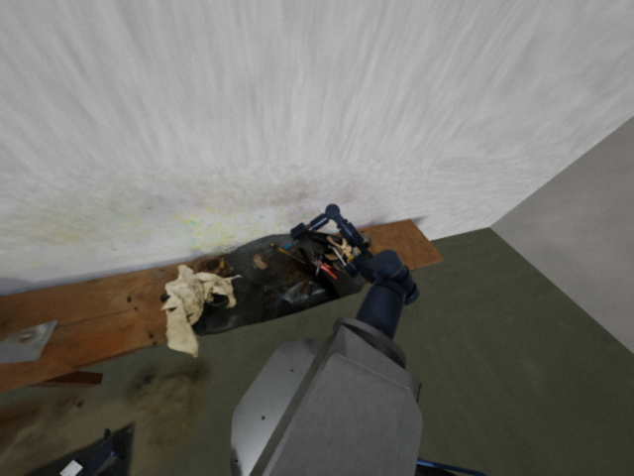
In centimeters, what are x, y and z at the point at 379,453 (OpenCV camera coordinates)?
(3.9, 13.5, 11.8)

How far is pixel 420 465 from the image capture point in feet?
1.132

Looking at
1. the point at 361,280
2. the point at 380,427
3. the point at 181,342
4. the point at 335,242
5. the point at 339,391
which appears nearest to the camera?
the point at 380,427

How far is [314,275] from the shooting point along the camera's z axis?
1061mm

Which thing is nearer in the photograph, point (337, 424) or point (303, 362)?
point (337, 424)

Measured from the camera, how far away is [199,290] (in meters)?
0.803

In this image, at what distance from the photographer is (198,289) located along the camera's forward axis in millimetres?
804

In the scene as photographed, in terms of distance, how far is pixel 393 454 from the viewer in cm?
11.9

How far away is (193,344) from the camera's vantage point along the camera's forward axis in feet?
2.498

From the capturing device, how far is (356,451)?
123 millimetres

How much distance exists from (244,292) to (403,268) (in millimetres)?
751

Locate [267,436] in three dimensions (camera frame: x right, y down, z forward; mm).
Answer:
(-194, 785, 745)

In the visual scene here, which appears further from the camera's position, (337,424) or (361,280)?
(361,280)

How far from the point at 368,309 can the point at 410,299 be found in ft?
0.561

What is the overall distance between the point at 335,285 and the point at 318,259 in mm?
184

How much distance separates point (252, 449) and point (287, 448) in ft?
2.949

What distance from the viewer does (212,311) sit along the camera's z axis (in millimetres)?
858
